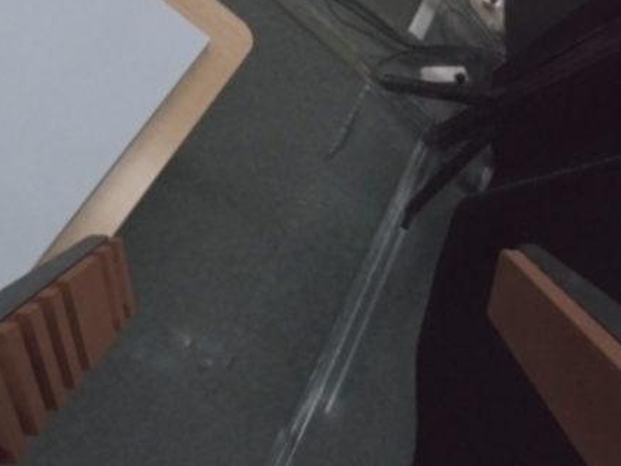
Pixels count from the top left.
What distance separates the spot at pixel <423, 445> from the camera? Answer in m. 1.20 m
What distance separates the spot at pixel <9, 278> from the camera? Answer in m. 0.38 m
What distance separates the spot at pixel <339, 245> from the camera? Answer in m. 1.21 m
